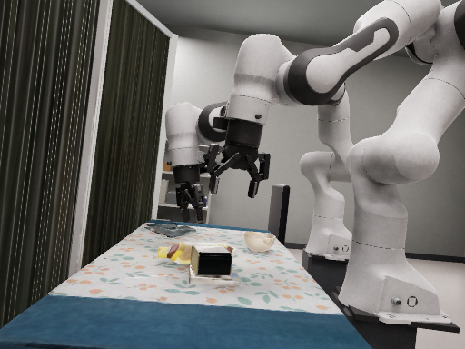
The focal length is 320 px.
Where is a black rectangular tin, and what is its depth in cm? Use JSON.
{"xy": [212, 264], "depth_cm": 76.0}
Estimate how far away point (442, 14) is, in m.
0.698
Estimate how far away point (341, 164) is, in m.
1.156
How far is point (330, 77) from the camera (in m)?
0.572
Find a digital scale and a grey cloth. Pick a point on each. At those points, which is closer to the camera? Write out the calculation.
Digital scale: pixel (217, 281), depth ~ 76.0 cm
Grey cloth: pixel (166, 229), depth ~ 129.5 cm
Comparison: 76.0 < 129.5
Answer: digital scale
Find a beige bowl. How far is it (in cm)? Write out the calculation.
Location: (260, 244)
Edge pixels: (244, 242), (274, 242)
Size in the image = 274 - 244 = 30 px
True size ~ 10.4 cm
Distance from the camera = focal length * true size / size in the image = 320 * 10.4 / 30 = 110.9 cm
